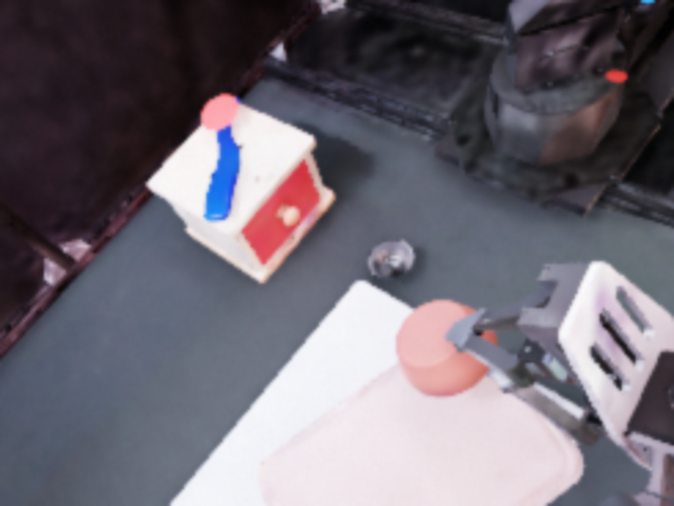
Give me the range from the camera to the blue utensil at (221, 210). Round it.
Somewhere near 56 centimetres.
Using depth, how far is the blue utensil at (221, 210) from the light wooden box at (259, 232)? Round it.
Just about 6 centimetres.
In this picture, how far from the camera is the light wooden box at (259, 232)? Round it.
Roughly 61 centimetres from the viewpoint.
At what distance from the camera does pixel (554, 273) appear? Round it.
That's 25 centimetres.
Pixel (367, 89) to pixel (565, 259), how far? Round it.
Straight line: 37 centimetres.
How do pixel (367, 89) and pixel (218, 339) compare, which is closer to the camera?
The nearer one is pixel (218, 339).
